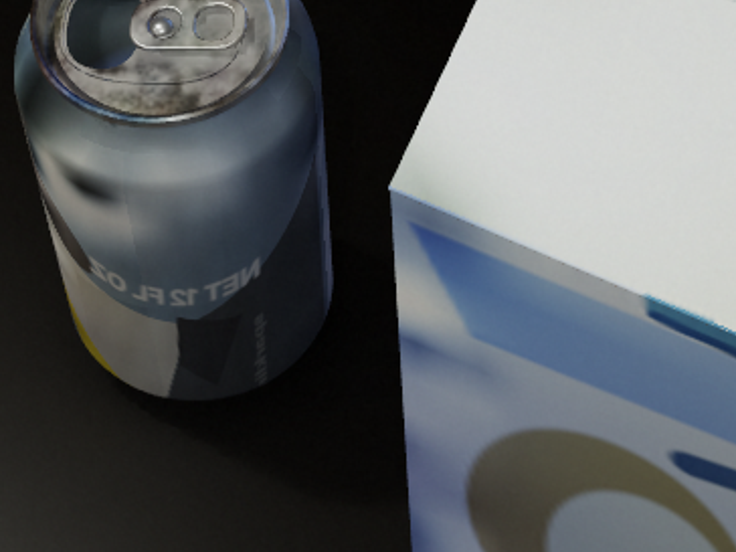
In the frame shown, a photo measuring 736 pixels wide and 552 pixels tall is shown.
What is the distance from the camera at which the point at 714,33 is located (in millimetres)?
242

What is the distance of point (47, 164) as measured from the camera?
481mm

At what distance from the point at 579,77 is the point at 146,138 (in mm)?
230

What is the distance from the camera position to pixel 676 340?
243mm

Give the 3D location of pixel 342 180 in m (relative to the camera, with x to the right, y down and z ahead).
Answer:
(-0.007, -0.025, 0.593)

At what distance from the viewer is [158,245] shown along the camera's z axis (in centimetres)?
48.7

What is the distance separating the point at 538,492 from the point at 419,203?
0.064 m

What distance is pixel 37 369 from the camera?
565mm

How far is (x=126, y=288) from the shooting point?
50.6cm

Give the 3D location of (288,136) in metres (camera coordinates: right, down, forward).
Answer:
(-0.017, -0.030, 0.475)

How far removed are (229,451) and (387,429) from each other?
39 millimetres

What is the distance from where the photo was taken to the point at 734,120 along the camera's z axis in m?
0.240

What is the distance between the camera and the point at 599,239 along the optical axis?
9.41 inches

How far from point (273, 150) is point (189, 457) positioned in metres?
0.108

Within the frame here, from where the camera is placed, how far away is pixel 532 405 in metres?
0.273

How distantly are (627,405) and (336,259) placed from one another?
1.056ft

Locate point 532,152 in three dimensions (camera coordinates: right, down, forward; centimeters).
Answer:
(1.8, -1.3, 24.2)
